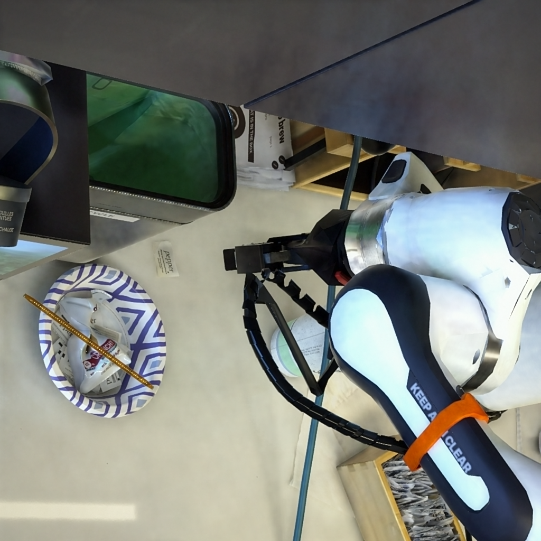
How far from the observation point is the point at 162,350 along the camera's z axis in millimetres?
1614

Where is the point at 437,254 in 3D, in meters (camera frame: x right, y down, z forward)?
(0.141, -0.014, 1.360)

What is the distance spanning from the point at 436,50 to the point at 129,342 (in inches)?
31.15

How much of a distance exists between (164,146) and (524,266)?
1.254ft

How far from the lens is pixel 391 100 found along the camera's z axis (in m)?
0.97

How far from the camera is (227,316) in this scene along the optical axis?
173.1cm

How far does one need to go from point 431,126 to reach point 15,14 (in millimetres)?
316

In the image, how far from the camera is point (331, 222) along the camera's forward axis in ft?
4.85

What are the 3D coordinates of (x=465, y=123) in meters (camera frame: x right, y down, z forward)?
(0.124, -0.094, 1.023)

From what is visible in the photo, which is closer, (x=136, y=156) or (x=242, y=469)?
(x=136, y=156)

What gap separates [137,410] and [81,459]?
0.290 feet

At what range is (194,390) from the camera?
1.68 m

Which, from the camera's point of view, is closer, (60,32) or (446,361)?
(60,32)

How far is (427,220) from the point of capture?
1.37 metres

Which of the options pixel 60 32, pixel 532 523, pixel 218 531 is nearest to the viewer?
pixel 60 32

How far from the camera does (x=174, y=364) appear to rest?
1.67 metres

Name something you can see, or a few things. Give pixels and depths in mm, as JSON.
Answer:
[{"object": "pepper packet", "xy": [163, 258], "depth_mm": 1688}]

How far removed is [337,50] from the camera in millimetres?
890
